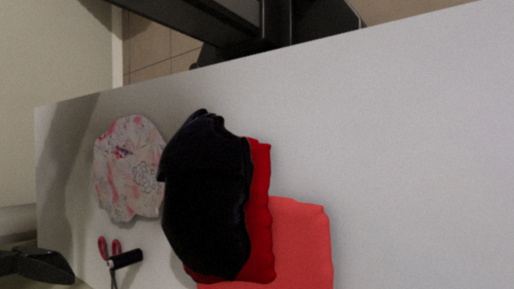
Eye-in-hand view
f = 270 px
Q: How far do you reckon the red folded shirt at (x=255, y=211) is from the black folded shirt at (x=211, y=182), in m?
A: 0.054 meters
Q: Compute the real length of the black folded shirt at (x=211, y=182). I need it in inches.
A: 7.4 inches
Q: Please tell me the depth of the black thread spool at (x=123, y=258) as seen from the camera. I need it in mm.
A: 444 millimeters
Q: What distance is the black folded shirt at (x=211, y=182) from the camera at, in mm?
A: 282 millimeters
